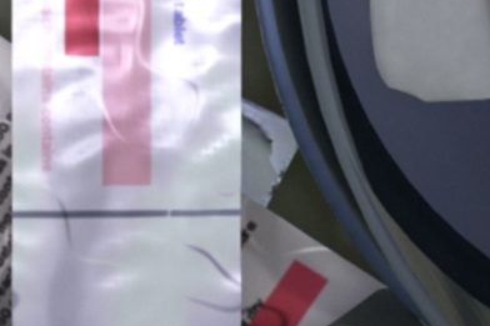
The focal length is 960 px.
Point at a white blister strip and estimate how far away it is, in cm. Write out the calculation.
Location: (138, 270)
Edge pixels: (12, 41), (241, 41)
Apparent size = 241 - 12 = 229 px
Physical size ~ 4.2 cm
Depth = focal length * physical size / apparent size = 960 * 4.2 / 229 = 17.6 cm
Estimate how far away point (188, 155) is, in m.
0.176
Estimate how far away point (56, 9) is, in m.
0.175
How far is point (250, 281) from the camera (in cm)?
18.4
